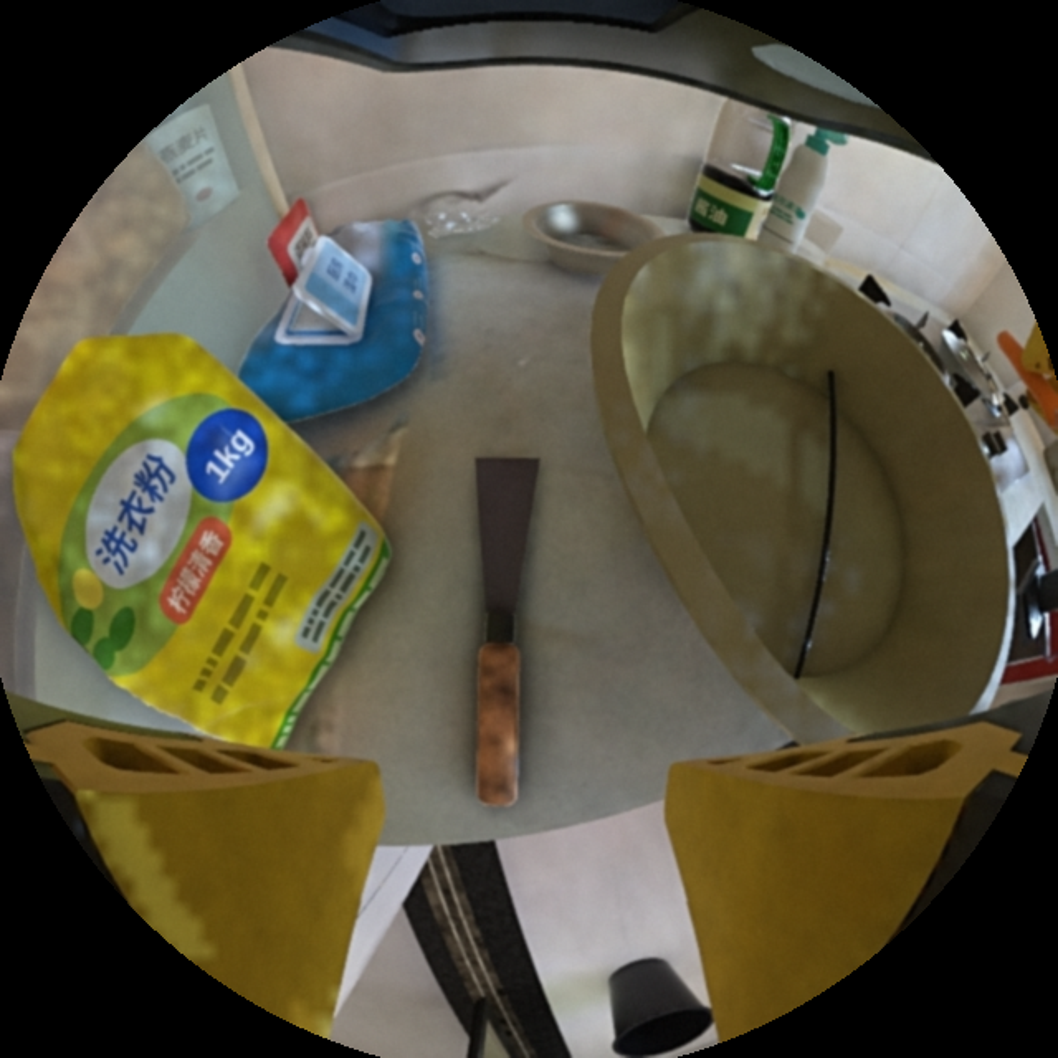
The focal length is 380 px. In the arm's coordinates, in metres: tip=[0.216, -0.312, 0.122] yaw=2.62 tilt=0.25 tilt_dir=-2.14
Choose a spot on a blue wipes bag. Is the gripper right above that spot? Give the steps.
Blue wipes bag: pixel (379, 333)
Where the gripper would land: (523, 713)
Gap right in the picture ≈ -0.109 m
Gap up in the picture ≈ 0.243 m
Picture right, in the arm's axes = (cos(yaw), sin(yaw)) = (cos(2.62), sin(2.62)) = (-0.867, 0.498)
Picture up, in the arm's axes = (-sin(yaw), cos(yaw)) = (-0.498, -0.867)
Move = gap right × picture right + gap up × picture up = -0.109 × (-0.867, 0.498) + 0.243 × (-0.498, -0.867) = (-0.027, -0.265) m
New position = tip + move = (0.216, -0.312) + (-0.027, -0.265) = (0.189, -0.577) m
Distance to move = √((-0.027)² + (-0.265)²) = 0.266 m
Lined up (within 0.02 m)? 0.266 ≥ 0.02, so no
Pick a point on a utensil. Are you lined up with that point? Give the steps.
Utensil: pixel (514, 511)
Where the gripper would land: (523, 713)
Gap right in the picture ≈ -0.005 m
Gap up in the picture ≈ 0.110 m
Picture right, in the arm's axes = (cos(yaw), sin(yaw)) = (cos(2.62), sin(2.62)) = (-0.867, 0.498)
Picture up, in the arm's axes = (-sin(yaw), cos(yaw)) = (-0.498, -0.867)
Move = gap right × picture right + gap up × picture up = -0.005 × (-0.867, 0.498) + 0.110 × (-0.498, -0.867) = (-0.050, -0.098) m
New position = tip + move = (0.216, -0.312) + (-0.050, -0.098) = (0.166, -0.410) m
Distance to move = √((-0.050)² + (-0.098)²) = 0.110 m
Lined up (within 0.02 m)? 0.110 ≥ 0.02, so no
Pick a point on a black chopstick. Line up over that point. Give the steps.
Black chopstick: pixel (819, 590)
Where the gripper would land: (523, 713)
Gap right in the picture ≈ 0.177 m
Gap up in the picture ≈ 0.055 m
Picture right, in the arm's axes = (cos(yaw), sin(yaw)) = (cos(2.62), sin(2.62)) = (-0.867, 0.498)
Picture up, in the arm's axes = (-sin(yaw), cos(yaw)) = (-0.498, -0.867)
Move = gap right × picture right + gap up × picture up = 0.177 × (-0.867, 0.498) + 0.055 × (-0.498, -0.867) = (-0.181, 0.040) m
New position = tip + move = (0.216, -0.312) + (-0.181, 0.040) = (0.035, -0.272) m
Distance to move = √((-0.181)² + 0.040²) = 0.185 m
Already lined up (within 0.02 m)? 0.185 ≥ 0.02, so no
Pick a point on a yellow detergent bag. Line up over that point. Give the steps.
Yellow detergent bag: pixel (171, 513)
Where the gripper would land: (523, 713)
Gap right in the picture ≈ -0.140 m
Gap up in the picture ≈ 0.067 m
Picture right, in the arm's axes = (cos(yaw), sin(yaw)) = (cos(2.62), sin(2.62)) = (-0.867, 0.498)
Picture up, in the arm's axes = (-sin(yaw), cos(yaw)) = (-0.498, -0.867)
Move = gap right × picture right + gap up × picture up = -0.140 × (-0.867, 0.498) + 0.067 × (-0.498, -0.867) = (0.088, -0.128) m
New position = tip + move = (0.216, -0.312) + (0.088, -0.128) = (0.304, -0.440) m
Distance to move = √(0.088² + (-0.128)²) = 0.155 m
Already lined up (within 0.02 m)? 0.155 ≥ 0.02, so no
